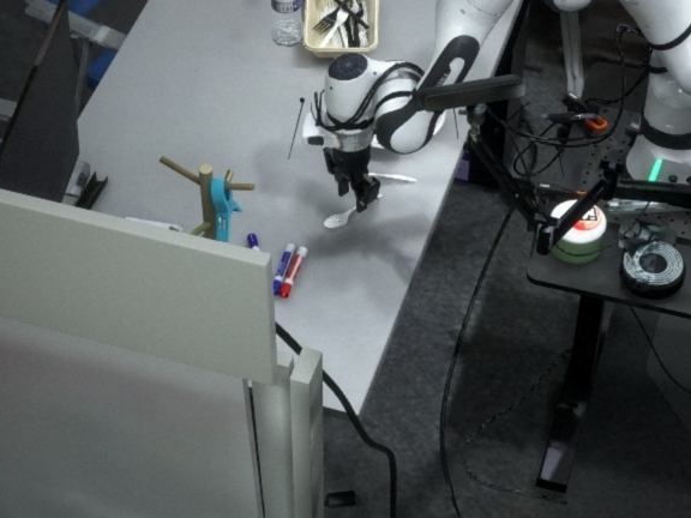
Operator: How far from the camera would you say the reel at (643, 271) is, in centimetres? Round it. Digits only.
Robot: 324
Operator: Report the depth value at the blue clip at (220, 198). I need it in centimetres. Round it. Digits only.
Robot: 301
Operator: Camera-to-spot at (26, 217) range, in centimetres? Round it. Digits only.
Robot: 198
